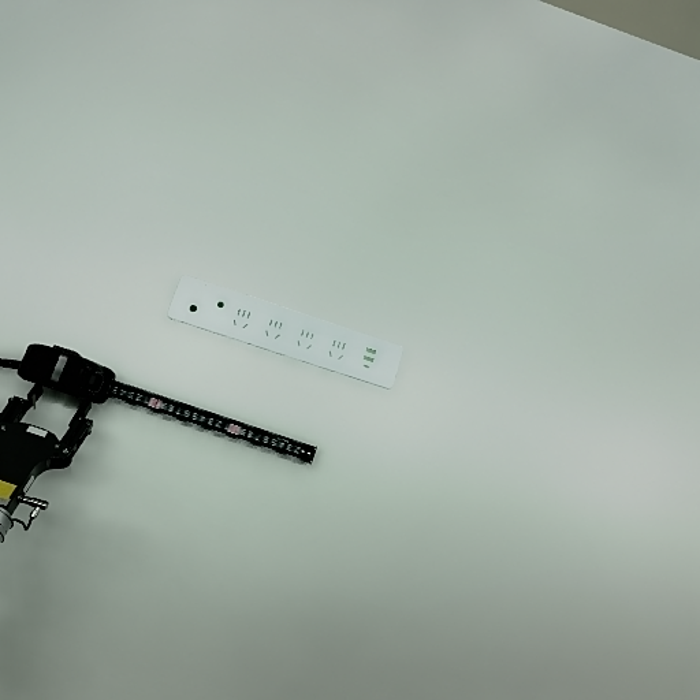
distance the white power strip at (194,312) and point (159,148)
A) 12.1 centimeters B) 22.7 centimeters
-> B)
distance from point (163,542) to point (561,162)?
A) 73.3 centimeters B) 42.1 centimeters C) 24.2 centimeters D) 13.9 centimeters
-> A)
Find the distance between point (692,166) and point (458,159).
A) 21.5 centimeters B) 35.3 centimeters
-> B)
Depth of point (458,159) from the viewer?
A) 47.4 centimeters B) 303.1 centimeters C) 163.3 centimeters D) 88.0 centimeters
-> D)
What's the straight distance from point (685,274) over to point (22,620)?
A) 95.3 centimeters B) 58.4 centimeters
-> A)
